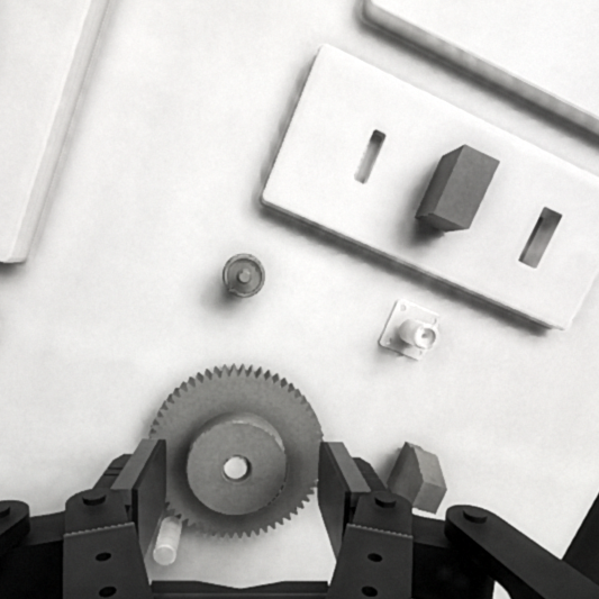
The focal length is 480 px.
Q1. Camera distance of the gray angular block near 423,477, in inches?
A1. 6.1 in

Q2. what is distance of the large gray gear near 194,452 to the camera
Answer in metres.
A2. 0.147 m

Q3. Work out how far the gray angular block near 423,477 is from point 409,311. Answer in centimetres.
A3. 5.7 cm

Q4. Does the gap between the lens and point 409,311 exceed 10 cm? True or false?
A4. true

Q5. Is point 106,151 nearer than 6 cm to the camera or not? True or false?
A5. false

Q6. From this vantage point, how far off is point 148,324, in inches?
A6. 6.4 in

